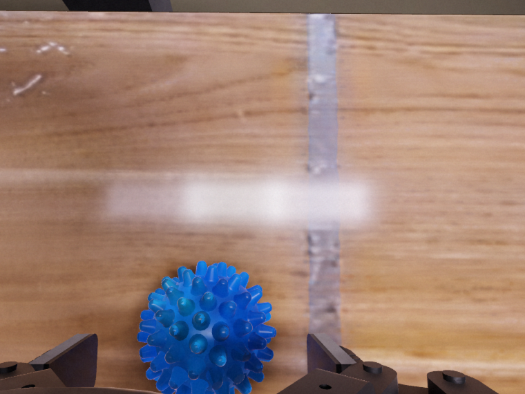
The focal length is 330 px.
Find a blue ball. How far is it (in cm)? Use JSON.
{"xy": [213, 327], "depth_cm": 13.9}
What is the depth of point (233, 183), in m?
0.206
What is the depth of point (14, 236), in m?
0.202
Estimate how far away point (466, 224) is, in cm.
20.2
